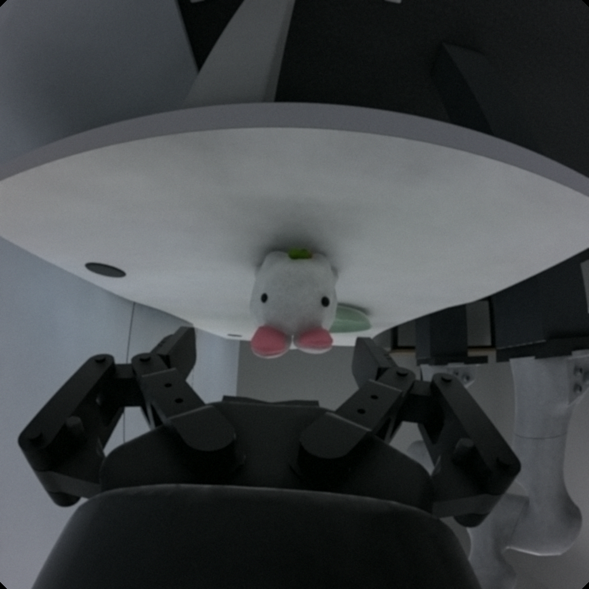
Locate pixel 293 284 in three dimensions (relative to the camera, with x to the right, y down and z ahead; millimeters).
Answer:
(-1, -7, 190)

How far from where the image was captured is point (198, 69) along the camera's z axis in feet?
2.229

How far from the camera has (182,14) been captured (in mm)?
468

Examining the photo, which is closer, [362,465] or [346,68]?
[362,465]

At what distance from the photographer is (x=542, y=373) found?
321mm

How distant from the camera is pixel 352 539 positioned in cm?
2.0

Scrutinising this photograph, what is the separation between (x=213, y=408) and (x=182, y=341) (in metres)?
0.065

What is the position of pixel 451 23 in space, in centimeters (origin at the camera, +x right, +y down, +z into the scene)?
(43.3, -74.7, 43.5)

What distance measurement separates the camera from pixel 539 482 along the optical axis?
267 mm

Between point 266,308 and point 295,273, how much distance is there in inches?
1.28

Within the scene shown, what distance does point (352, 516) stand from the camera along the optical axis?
23 mm

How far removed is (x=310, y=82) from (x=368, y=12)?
318 mm

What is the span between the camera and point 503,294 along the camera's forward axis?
1.410 ft

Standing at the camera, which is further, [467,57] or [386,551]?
[467,57]

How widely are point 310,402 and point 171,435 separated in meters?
0.044

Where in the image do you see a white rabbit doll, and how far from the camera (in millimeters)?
(290, 316), 192 millimeters

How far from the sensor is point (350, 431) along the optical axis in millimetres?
60

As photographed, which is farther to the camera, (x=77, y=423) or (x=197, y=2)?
(x=197, y=2)
